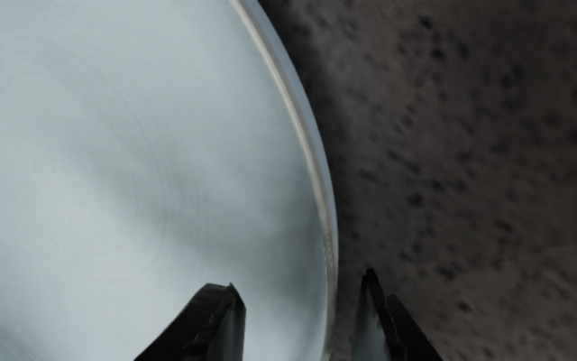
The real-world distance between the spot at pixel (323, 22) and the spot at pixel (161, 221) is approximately 2.5 inches.
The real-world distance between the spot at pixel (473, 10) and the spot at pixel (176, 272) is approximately 3.7 inches.
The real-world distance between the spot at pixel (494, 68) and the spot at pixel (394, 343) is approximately 1.8 inches.
